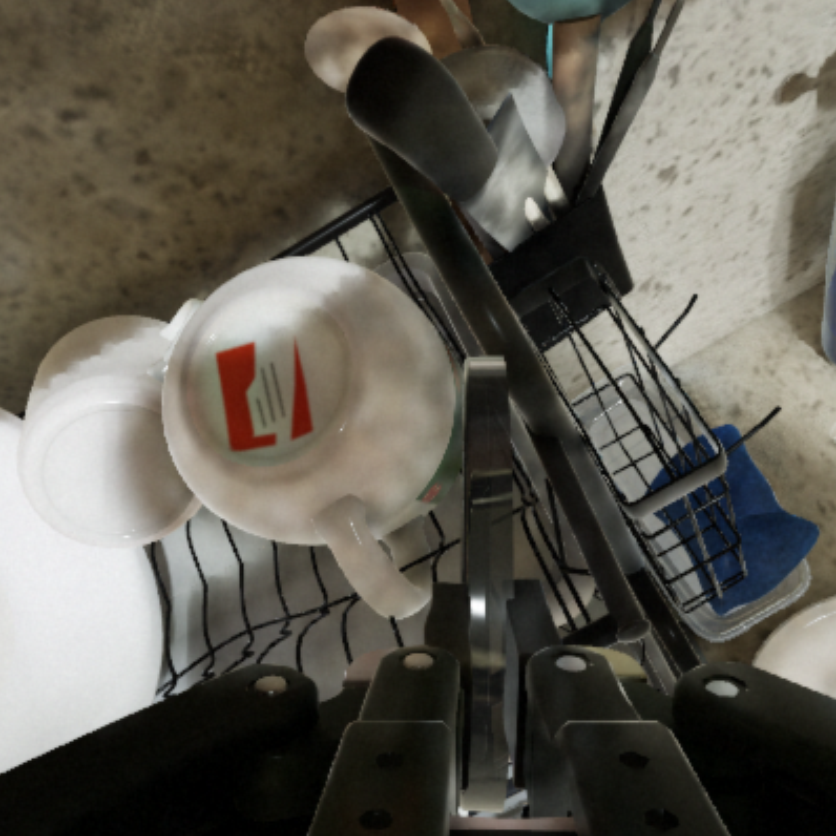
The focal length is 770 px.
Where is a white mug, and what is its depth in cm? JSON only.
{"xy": [326, 358], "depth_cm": 27.7}
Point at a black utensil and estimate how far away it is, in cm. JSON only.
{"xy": [448, 129], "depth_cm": 22.2}
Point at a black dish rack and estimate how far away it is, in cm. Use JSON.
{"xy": [524, 280], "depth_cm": 40.2}
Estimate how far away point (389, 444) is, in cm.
27.6
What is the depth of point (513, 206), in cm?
34.7
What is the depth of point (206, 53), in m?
0.333
